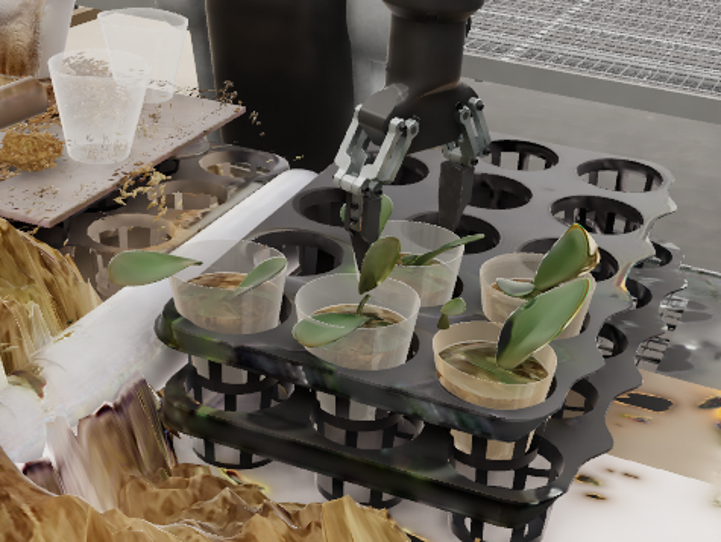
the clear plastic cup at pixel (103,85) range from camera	37.4 in
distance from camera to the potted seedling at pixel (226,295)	31.1 in
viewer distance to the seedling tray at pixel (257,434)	30.3 in
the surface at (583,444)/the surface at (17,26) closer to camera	the surface at (583,444)
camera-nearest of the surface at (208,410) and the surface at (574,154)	the surface at (208,410)
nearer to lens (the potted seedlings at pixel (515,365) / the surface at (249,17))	the potted seedlings at pixel (515,365)
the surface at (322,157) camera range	53.2 in
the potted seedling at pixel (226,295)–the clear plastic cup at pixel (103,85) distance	9.8 in
